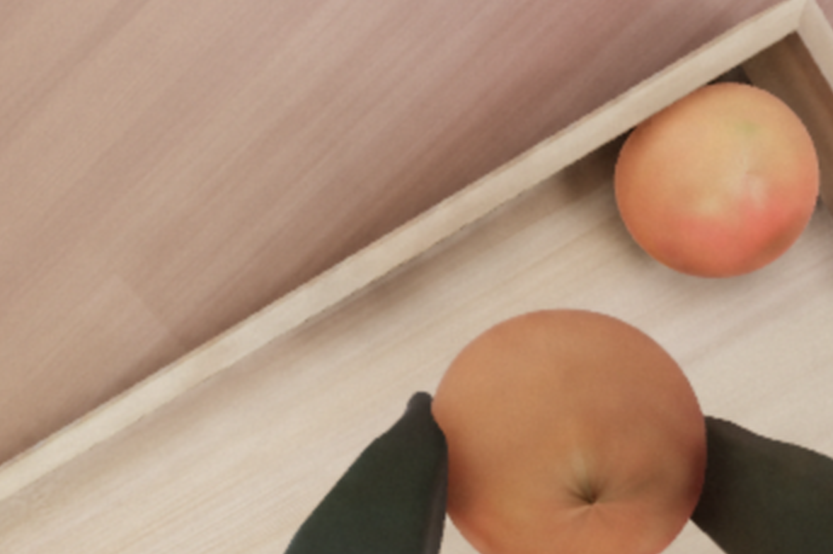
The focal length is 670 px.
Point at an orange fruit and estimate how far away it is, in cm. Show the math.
Position in the image: (616, 434)
Endpoints: (448, 464), (704, 427)
Apparent span = √((704 - 448)² + (464 - 427)²) = 259 px
Physical span ≈ 4.6 cm
Depth = focal length · physical span / apparent span = 670 · 4.6 / 259 = 11.9 cm
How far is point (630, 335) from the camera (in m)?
0.12
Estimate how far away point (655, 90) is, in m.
0.18
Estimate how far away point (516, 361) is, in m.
0.12
